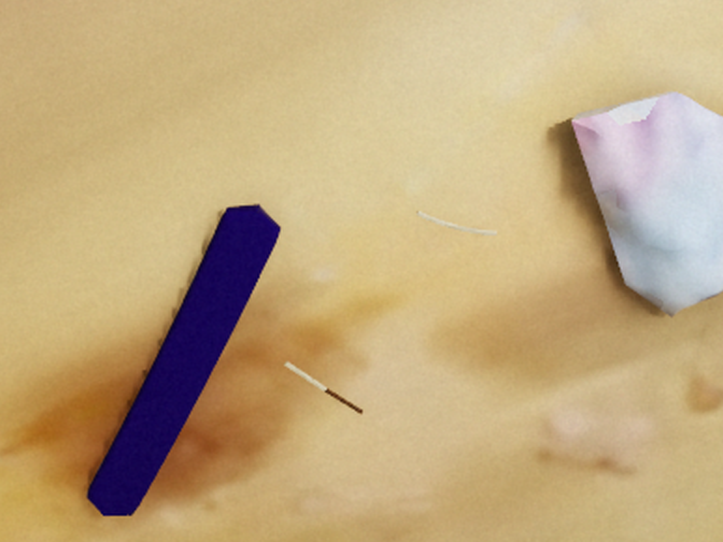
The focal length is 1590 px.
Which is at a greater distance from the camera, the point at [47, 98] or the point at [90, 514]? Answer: the point at [90, 514]
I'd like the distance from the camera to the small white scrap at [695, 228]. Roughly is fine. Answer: about 27 centimetres
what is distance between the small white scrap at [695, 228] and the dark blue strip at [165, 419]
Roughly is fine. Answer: about 11 centimetres
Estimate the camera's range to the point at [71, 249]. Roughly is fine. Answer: about 29 centimetres
